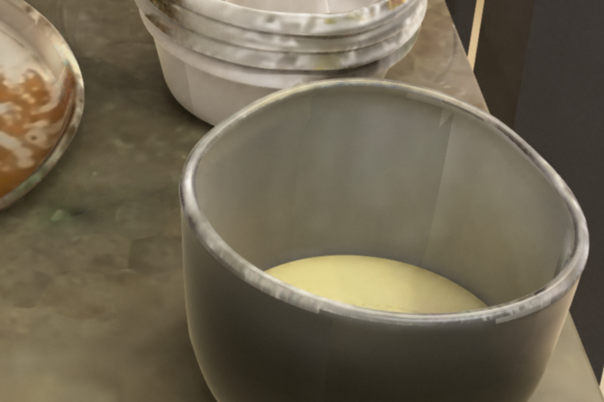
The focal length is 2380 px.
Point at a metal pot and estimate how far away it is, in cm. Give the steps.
Location: (326, 271)
Edge pixels: (182, 242), (588, 242)
Size in pixels = 588 - 182 = 406 px
Physical size ≈ 21.6 cm
Depth = focal length * physical size / size in pixels = 2380 * 21.6 / 406 = 126.6 cm
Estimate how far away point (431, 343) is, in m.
1.20
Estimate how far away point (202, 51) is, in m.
1.45
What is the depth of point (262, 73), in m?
1.46
